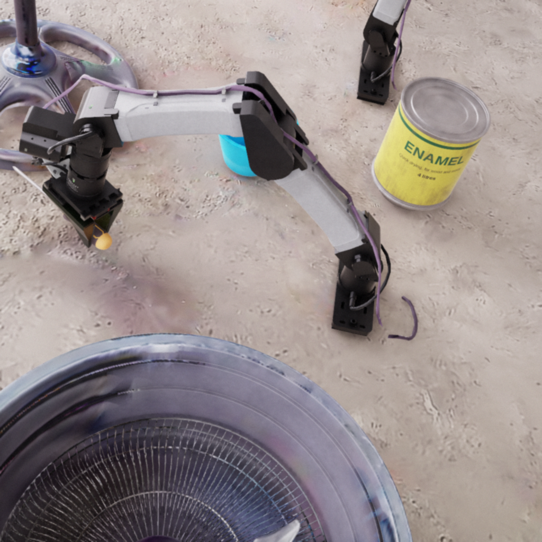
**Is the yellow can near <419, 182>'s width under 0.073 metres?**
no

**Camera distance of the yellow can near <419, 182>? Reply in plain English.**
The depth is 1.40 metres.

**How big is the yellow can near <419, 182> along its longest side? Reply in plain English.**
It's 0.26 metres long.

